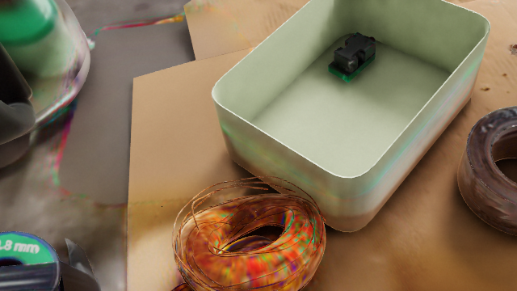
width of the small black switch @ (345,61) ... 25 millimetres.
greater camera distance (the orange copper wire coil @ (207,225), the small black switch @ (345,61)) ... The small black switch.
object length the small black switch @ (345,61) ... 49 millimetres.
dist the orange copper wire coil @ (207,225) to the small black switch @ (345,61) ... 193 millimetres.
